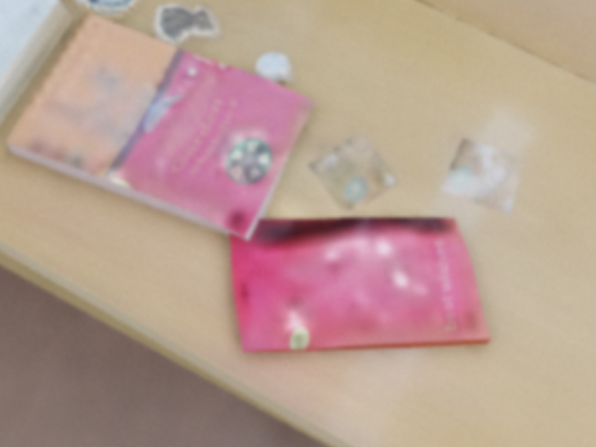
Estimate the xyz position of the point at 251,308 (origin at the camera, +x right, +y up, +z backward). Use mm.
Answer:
(-38, -69, -697)

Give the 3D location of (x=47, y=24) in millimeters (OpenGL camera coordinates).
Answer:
(-230, 183, -789)

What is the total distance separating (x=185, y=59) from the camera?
793 millimetres

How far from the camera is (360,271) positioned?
721 mm

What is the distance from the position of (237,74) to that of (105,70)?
4.72 inches

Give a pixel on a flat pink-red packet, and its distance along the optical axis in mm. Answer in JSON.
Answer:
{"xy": [367, 306], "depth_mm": 707}

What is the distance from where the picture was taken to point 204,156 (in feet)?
2.45

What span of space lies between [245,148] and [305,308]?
6.09 inches

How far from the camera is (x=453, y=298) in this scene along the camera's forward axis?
716 mm

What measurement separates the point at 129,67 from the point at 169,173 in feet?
0.39

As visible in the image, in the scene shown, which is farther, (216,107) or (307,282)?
(216,107)

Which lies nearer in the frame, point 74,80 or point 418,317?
point 418,317

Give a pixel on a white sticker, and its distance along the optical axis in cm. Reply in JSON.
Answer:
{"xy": [282, 68], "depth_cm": 82.0}

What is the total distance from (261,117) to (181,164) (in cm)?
8.6

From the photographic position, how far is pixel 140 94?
0.77 m

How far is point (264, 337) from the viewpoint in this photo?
0.69m

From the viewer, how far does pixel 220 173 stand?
74.0cm

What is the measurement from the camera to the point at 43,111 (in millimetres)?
752
